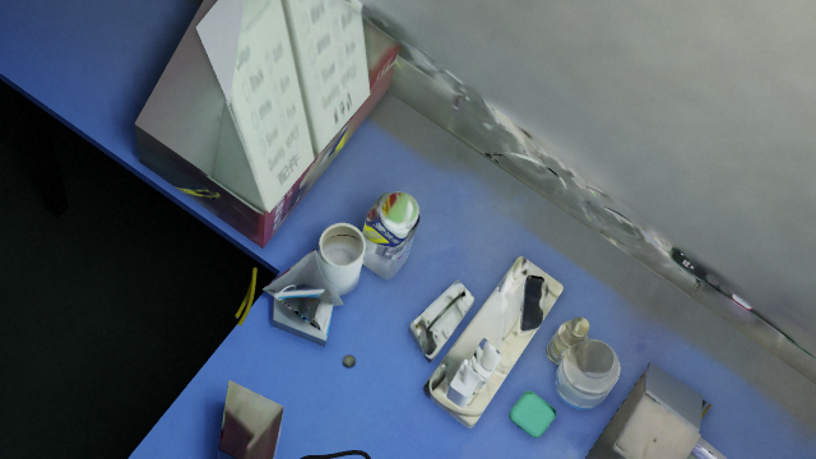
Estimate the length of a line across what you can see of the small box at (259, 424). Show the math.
Physical size: about 6.7 cm
Edge pixels: (223, 419), (281, 428)
Size in pixels = sqrt((281 - 223)^2 + (428 - 419)^2) = 59 px
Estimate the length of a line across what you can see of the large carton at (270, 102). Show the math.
Physical size: about 24.4 cm
Edge pixels: (181, 39), (339, 150)
Size in pixels = sqrt((339 - 181)^2 + (150 - 39)^2) = 193 px
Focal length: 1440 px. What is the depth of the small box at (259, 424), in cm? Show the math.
Depth = focal length * physical size / size in pixels = 1440 * 6.7 / 59 = 163.5 cm
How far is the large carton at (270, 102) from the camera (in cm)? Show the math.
Depth = focal length * physical size / size in pixels = 1440 * 24.4 / 193 = 182.1 cm
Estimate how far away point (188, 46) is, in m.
1.805
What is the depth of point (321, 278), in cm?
177.6
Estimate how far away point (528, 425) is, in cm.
175.9
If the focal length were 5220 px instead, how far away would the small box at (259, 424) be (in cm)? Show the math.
Depth = focal length * physical size / size in pixels = 5220 * 6.7 / 59 = 592.8 cm
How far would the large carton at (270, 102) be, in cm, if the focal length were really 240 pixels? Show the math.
Depth = focal length * physical size / size in pixels = 240 * 24.4 / 193 = 30.3 cm
